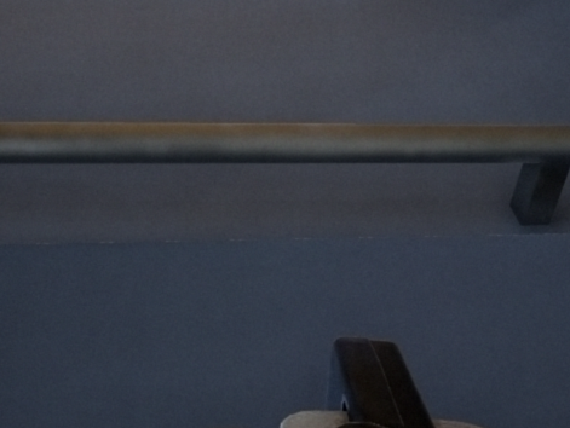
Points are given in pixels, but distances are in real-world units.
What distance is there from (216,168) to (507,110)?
134 mm

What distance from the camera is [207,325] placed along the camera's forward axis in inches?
9.14

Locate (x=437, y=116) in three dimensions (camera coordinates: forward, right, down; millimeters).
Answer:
(364, 63, -40)

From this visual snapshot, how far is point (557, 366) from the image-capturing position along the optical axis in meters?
0.233

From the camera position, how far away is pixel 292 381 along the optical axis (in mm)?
219

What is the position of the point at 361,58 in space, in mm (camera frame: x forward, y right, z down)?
(400, 34, -70)

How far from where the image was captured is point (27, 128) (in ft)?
0.858

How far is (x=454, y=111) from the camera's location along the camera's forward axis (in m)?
0.369

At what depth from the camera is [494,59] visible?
1.350 feet

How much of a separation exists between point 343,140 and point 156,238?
6.8 centimetres

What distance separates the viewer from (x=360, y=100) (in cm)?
36.9

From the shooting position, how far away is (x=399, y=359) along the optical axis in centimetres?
15.9

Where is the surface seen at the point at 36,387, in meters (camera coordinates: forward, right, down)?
(0.209, -0.061, 0.042)

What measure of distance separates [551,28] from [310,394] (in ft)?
0.971

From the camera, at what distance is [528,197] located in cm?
30.2
